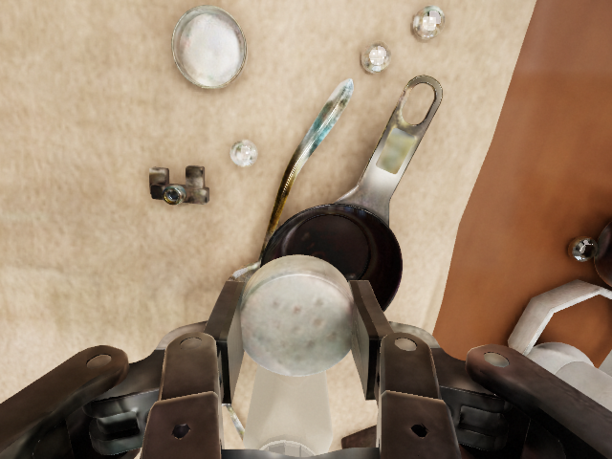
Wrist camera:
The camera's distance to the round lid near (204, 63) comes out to 0.222 m.
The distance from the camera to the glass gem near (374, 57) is 0.219 m.
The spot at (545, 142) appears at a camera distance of 0.246 m.
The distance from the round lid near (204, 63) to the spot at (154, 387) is 0.201 m.
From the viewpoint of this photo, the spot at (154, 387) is 0.080 m away.
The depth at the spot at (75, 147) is 0.239 m.
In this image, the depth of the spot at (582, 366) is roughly 0.240 m.
